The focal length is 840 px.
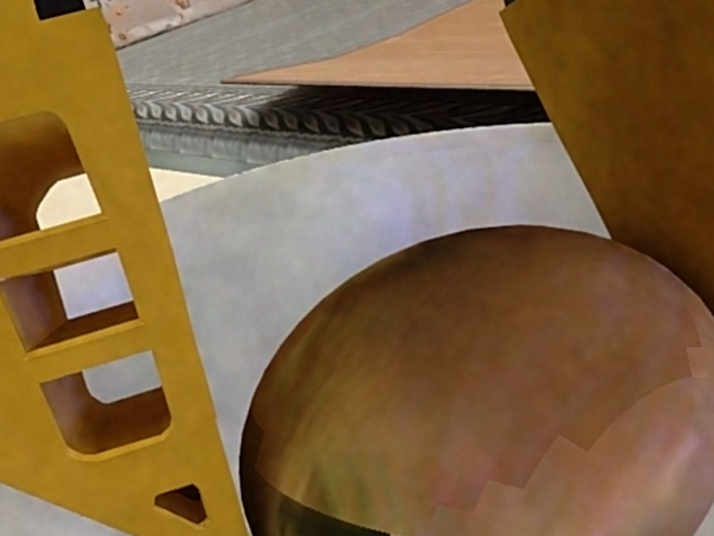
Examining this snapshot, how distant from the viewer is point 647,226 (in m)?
0.114

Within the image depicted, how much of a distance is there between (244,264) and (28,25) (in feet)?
0.420

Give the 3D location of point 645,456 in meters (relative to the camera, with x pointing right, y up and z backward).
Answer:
(0.027, -0.018, -0.082)

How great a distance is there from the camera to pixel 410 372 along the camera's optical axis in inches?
3.34

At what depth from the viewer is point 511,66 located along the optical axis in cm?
62.0

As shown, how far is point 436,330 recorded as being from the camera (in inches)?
3.43

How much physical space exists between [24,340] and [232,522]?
3.0 centimetres

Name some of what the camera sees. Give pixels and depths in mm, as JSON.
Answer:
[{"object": "brown ovoid", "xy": [502, 418], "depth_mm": 80}, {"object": "light brown slab", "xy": [461, 42], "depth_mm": 761}]

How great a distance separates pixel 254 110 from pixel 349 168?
53.9 centimetres

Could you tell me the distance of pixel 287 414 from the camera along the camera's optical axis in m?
0.091

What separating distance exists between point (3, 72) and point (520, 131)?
0.144m

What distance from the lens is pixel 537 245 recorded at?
0.320 feet

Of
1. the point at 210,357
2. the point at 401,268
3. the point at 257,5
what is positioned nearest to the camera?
the point at 401,268

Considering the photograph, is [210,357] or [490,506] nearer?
[490,506]

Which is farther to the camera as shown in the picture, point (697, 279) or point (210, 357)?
point (210, 357)

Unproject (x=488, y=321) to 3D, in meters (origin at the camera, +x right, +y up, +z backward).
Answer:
(0.013, -0.006, -0.087)

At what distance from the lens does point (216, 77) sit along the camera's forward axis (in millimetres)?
839

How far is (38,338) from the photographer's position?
8.2 centimetres
